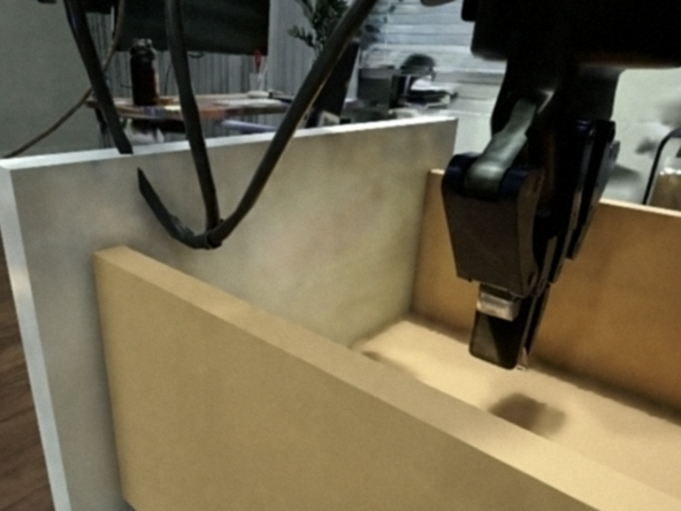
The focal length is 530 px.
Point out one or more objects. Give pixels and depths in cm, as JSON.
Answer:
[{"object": "dark bottle", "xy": [144, 75], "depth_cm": 180.4}]

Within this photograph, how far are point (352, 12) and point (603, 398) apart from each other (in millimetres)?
262

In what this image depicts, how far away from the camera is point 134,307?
6.64 inches

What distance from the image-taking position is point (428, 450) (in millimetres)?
106

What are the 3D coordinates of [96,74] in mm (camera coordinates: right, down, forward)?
(-82, -60, 172)

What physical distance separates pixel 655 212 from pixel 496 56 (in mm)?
143

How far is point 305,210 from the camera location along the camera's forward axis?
0.873 feet

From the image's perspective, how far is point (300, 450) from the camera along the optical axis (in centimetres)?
13.1

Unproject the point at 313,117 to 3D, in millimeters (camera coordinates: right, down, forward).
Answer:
(-102, -469, 1845)

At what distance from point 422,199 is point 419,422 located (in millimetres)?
269

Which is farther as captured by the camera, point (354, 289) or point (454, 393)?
point (354, 289)

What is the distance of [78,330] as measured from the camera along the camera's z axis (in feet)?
0.594

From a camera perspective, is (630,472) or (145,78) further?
(145,78)

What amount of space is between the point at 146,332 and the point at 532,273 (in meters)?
0.141

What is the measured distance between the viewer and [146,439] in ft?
0.614

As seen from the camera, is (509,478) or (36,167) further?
(36,167)

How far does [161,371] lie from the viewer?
0.167 metres

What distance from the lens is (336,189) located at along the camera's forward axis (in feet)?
0.926
